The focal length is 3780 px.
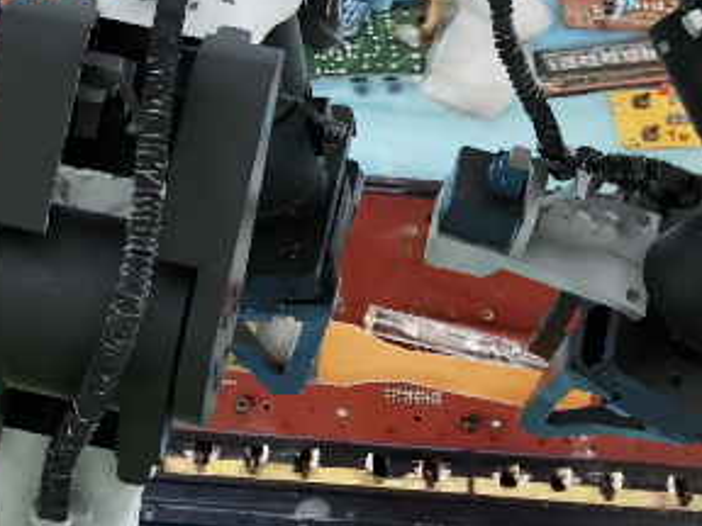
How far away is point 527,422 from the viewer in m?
1.582

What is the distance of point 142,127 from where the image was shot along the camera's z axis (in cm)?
116.9

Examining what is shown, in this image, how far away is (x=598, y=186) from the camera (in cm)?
182.4

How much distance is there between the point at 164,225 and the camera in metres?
1.204

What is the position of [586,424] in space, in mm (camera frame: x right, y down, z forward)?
(98, 67, 1569)

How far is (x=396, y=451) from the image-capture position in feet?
5.554

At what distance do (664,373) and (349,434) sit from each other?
22.1 centimetres

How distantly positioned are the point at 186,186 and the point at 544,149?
30.5cm

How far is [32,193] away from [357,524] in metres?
0.487

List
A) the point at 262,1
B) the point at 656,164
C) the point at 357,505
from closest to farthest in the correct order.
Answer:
the point at 262,1 → the point at 656,164 → the point at 357,505

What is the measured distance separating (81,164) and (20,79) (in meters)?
0.053

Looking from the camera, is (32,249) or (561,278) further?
(561,278)

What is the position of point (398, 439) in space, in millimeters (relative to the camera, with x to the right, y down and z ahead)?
(21, 79, 1686)

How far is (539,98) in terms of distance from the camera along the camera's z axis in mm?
1468

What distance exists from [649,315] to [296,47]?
178mm

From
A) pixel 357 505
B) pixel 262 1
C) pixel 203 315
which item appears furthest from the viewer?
pixel 357 505

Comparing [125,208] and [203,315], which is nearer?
[203,315]

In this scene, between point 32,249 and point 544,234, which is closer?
point 32,249

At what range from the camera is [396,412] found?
169.6cm

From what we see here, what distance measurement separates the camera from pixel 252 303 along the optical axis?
151.4 centimetres

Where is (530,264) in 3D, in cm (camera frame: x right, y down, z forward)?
(7.1, 0.0, 150.2)

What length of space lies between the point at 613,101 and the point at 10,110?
2.349 ft

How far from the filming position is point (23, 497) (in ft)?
4.137
